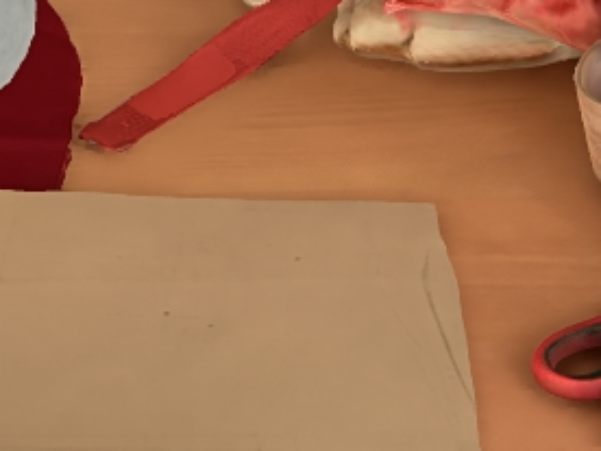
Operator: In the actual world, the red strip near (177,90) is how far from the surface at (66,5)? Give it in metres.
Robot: 0.1 m
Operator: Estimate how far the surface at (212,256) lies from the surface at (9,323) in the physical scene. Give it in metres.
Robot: 0.1 m
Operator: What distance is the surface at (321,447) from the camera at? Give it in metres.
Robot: 2.9 m
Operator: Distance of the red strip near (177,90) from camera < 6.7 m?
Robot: yep
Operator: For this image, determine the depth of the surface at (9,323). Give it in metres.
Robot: 2.9 m
